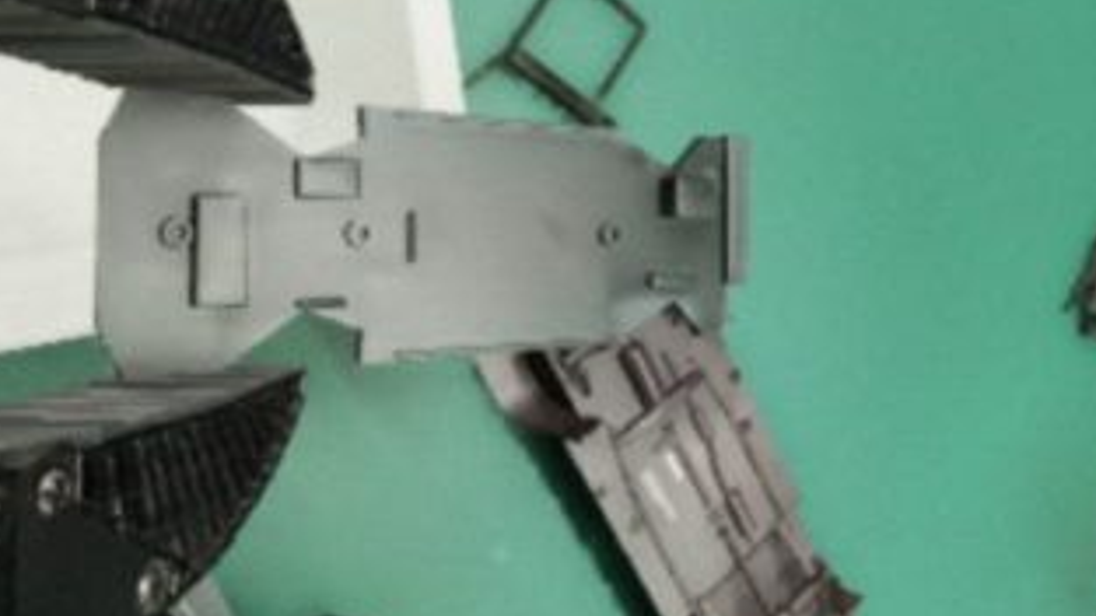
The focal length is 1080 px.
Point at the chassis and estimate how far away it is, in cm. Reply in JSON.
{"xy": [667, 467], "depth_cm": 35.9}
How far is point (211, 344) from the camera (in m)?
0.18
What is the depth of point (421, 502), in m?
0.33
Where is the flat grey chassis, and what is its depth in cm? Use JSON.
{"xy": [190, 281], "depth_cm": 17.4}
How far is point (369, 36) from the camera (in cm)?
28.4
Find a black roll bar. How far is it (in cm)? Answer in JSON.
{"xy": [530, 71], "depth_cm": 35.0}
